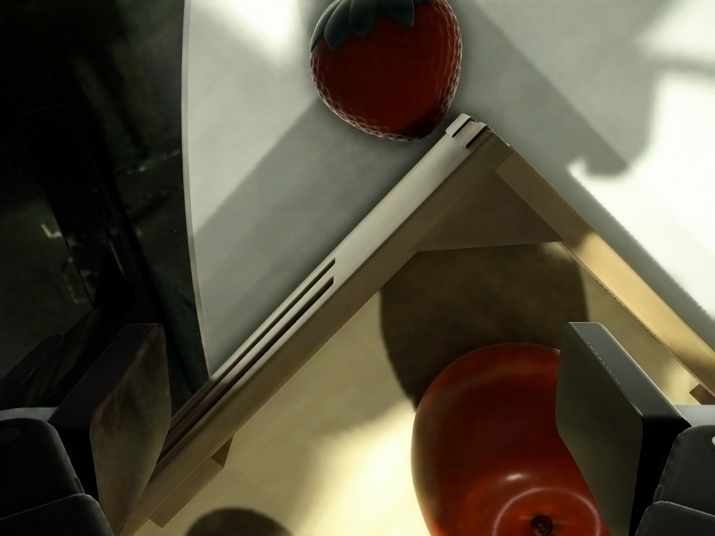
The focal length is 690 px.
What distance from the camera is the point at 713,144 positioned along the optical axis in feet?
0.79

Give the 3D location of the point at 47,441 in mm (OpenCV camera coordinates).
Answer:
(-37, 21, 83)

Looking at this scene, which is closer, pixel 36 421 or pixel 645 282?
pixel 36 421

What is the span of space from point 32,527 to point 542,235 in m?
0.16

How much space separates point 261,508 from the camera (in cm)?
27.6

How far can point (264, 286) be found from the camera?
0.25m

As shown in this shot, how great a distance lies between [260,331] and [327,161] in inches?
2.56

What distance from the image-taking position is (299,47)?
230mm

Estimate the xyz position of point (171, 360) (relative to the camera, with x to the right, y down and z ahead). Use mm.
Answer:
(-286, 142, 1063)

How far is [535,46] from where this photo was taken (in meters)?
0.23

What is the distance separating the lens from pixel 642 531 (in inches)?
2.48

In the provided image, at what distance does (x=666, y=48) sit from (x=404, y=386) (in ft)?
0.49

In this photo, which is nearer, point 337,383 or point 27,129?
point 337,383

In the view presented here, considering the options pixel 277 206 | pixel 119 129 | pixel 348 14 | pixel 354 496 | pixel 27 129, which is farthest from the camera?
pixel 119 129

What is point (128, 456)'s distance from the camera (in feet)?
0.35

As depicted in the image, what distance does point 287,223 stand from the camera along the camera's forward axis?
247mm

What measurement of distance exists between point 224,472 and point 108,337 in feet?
1.89
